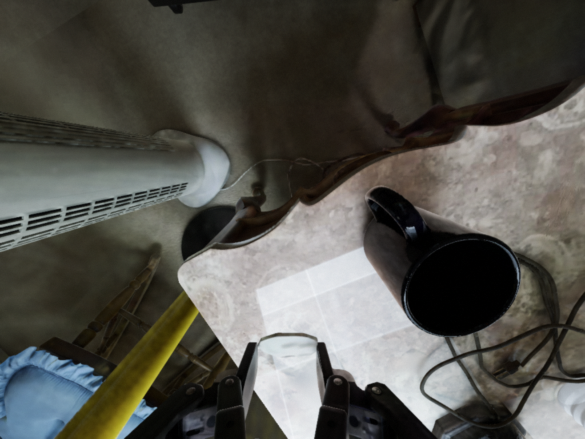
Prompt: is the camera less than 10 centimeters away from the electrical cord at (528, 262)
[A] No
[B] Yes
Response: A

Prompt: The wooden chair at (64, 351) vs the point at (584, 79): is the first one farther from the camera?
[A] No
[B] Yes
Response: B

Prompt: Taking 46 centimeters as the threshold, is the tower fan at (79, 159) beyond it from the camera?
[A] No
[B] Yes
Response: A

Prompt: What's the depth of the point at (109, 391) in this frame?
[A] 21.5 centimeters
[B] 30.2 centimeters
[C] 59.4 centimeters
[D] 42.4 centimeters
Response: B

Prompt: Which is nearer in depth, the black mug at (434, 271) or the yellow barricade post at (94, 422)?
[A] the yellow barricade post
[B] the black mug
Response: B

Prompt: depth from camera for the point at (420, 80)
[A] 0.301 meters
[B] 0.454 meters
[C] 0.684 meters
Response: C

